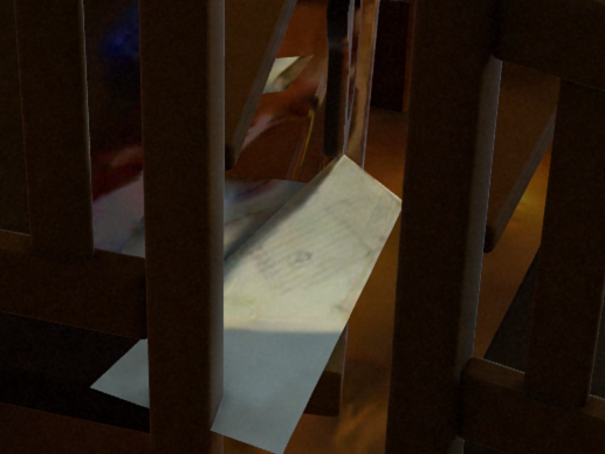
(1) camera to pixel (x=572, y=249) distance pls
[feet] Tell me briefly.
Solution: Approximately 6.2 ft.
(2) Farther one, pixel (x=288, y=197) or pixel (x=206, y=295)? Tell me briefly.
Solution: Pixel (x=288, y=197) is farther.
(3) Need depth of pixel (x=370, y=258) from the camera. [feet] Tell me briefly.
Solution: 7.5 ft from the camera.
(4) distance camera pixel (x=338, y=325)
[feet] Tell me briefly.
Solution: 7.3 ft from the camera.
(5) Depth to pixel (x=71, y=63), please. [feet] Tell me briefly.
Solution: Somewhere near 6.3 ft.
